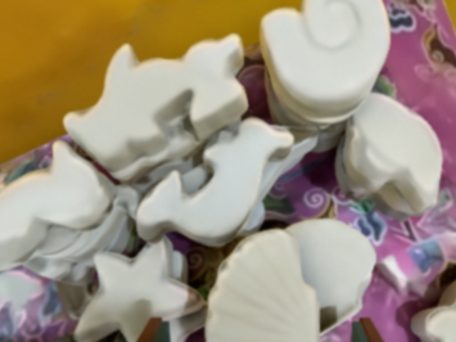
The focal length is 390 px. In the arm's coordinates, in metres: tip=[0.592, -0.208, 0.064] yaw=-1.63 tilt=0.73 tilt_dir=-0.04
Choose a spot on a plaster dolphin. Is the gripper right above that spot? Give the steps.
Plaster dolphin: pixel (204, 207)
Spot straight below the gripper: (261, 333)
Offset right in the picture: about -0.027 m
Offset up in the picture: about 0.055 m
Picture right, in the arm's axes = (cos(yaw), sin(yaw)) = (cos(-1.63), sin(-1.63)) = (-0.059, -0.998)
Picture up, in the arm's axes = (-sin(yaw), cos(yaw)) = (0.998, -0.059)
Move = offset right * picture right + offset up * picture up = -0.027 * (-0.059, -0.998) + 0.055 * (0.998, -0.059) = (0.056, 0.024) m
Goal = tip + move = (0.592, -0.208) + (0.056, 0.024) = (0.648, -0.184) m
Length of the move = sqrt(0.056^2 + 0.024^2) = 0.061 m
Lined up (within 0.02 m)? 0.061 >= 0.02, so no
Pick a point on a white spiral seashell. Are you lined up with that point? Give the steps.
White spiral seashell: pixel (323, 85)
Spot straight below the gripper: (261, 333)
Offset right in the picture: about 0.031 m
Offset up in the picture: about 0.109 m
Picture right, in the arm's axes = (cos(yaw), sin(yaw)) = (cos(-1.63), sin(-1.63)) = (-0.059, -0.998)
Picture up, in the arm's axes = (-sin(yaw), cos(yaw)) = (0.998, -0.059)
Move = offset right * picture right + offset up * picture up = 0.031 * (-0.059, -0.998) + 0.109 * (0.998, -0.059) = (0.107, -0.037) m
Goal = tip + move = (0.592, -0.208) + (0.107, -0.037) = (0.699, -0.245) m
Length of the move = sqrt(0.107^2 + (-0.037)^2) = 0.113 m
Lined up (within 0.02 m)? 0.113 >= 0.02, so no
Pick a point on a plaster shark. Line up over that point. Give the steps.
Plaster shark: pixel (210, 66)
Spot straight below the gripper: (261, 333)
Offset right in the picture: about -0.025 m
Offset up in the picture: about 0.121 m
Picture right, in the arm's axes = (cos(yaw), sin(yaw)) = (cos(-1.63), sin(-1.63)) = (-0.059, -0.998)
Picture up, in the arm's axes = (-sin(yaw), cos(yaw)) = (0.998, -0.059)
Move = offset right * picture right + offset up * picture up = -0.025 * (-0.059, -0.998) + 0.121 * (0.998, -0.059) = (0.122, 0.018) m
Goal = tip + move = (0.592, -0.208) + (0.122, 0.018) = (0.714, -0.190) m
Length of the move = sqrt(0.122^2 + 0.018^2) = 0.123 m
Lined up before the move (within 0.02 m)? 0.123 >= 0.02, so no
